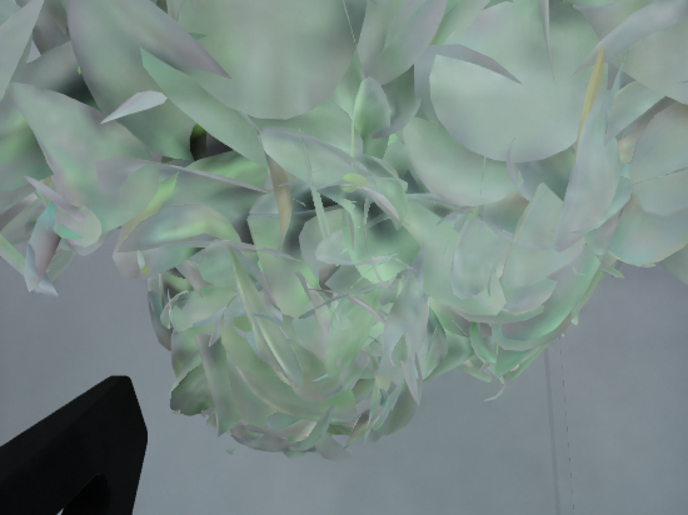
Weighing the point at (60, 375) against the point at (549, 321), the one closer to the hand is the point at (549, 321).
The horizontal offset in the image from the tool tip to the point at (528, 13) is 1.6 cm right.
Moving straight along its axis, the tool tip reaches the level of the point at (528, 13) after 3.1 cm.
